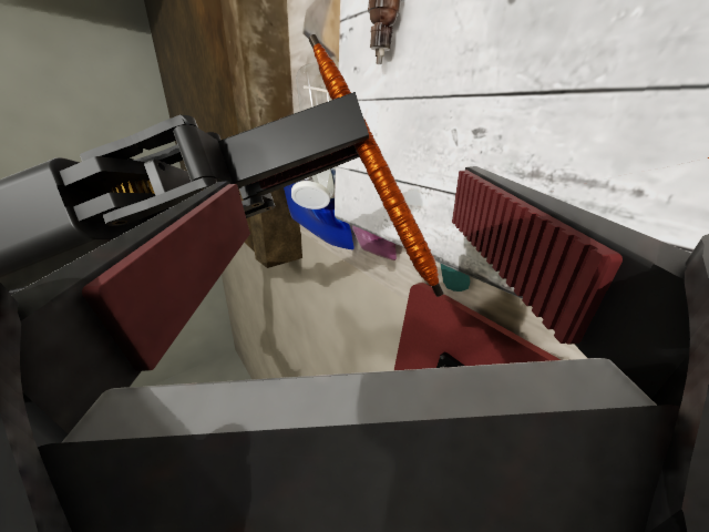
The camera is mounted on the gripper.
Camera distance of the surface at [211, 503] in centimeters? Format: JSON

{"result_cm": 1.9}

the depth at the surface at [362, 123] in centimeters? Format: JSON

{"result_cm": 13.9}

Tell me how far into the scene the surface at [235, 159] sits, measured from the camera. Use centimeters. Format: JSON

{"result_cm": 14.2}

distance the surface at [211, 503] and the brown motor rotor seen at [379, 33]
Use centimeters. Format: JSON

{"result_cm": 38.2}

